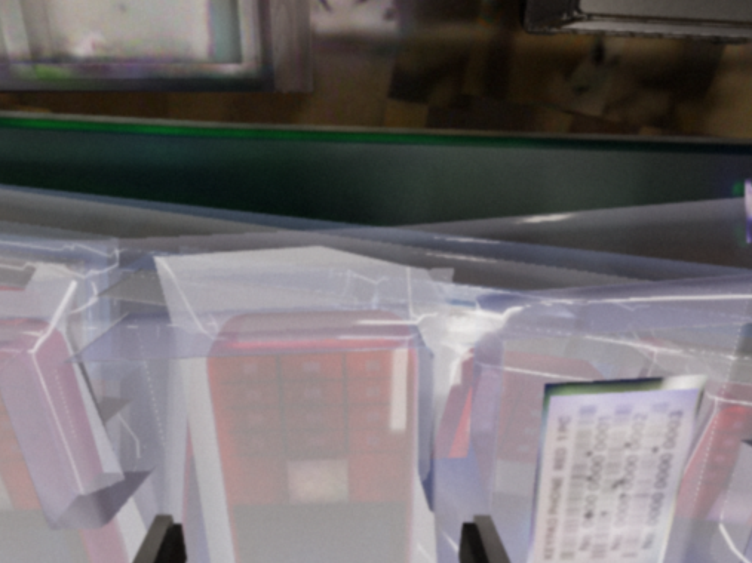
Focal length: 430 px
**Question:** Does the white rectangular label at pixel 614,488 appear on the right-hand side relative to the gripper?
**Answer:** yep

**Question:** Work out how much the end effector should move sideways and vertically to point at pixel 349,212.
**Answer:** right 0.8 cm, up 6.3 cm

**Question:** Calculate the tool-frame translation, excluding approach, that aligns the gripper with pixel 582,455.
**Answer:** right 6.9 cm, up 1.3 cm

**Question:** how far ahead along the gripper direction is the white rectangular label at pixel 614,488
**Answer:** around 1.4 cm

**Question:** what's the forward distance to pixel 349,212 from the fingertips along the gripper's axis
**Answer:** around 7.6 cm

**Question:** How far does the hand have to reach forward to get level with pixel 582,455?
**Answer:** around 1.3 cm

